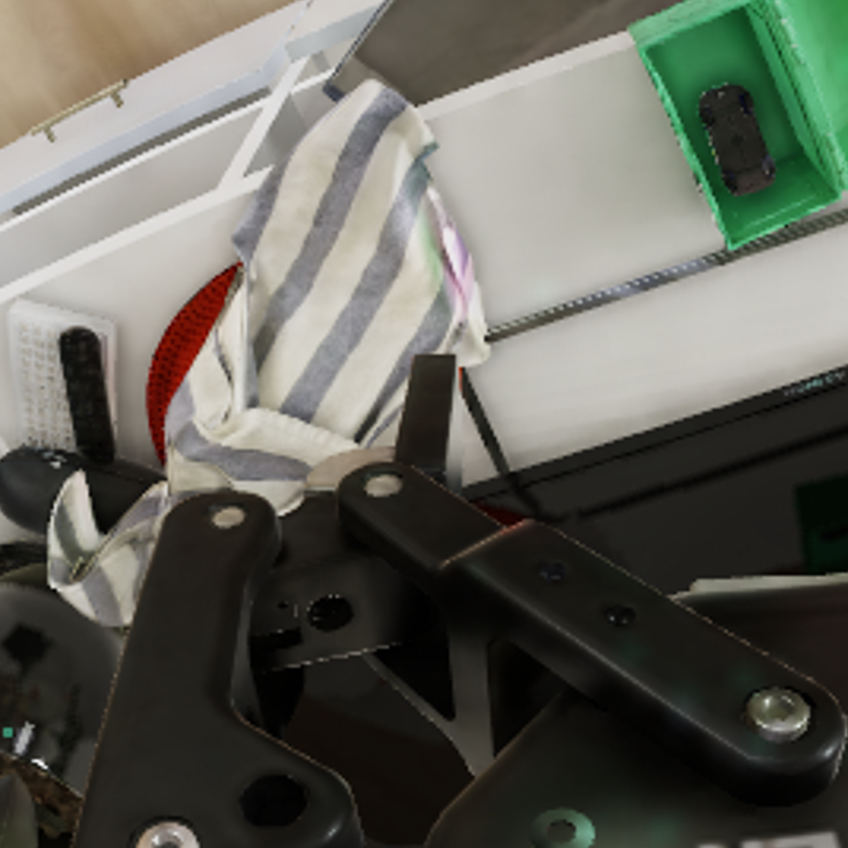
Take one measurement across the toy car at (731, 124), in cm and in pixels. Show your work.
True size ≈ 7.0 cm
Endpoints: (718, 85), (754, 192)
Size in pixels = √((754 − 718)² + (192 − 85)²) = 113 px
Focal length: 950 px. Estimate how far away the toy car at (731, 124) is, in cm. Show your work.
Depth = focal length × true size / size in pixels = 950 × 7.0 / 113 = 58.8 cm
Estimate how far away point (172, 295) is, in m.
0.64
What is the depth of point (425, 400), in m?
0.14
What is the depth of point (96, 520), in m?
0.66
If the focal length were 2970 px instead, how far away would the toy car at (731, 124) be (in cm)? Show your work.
Depth = focal length × true size / size in pixels = 2970 × 7.0 / 113 = 184.0 cm
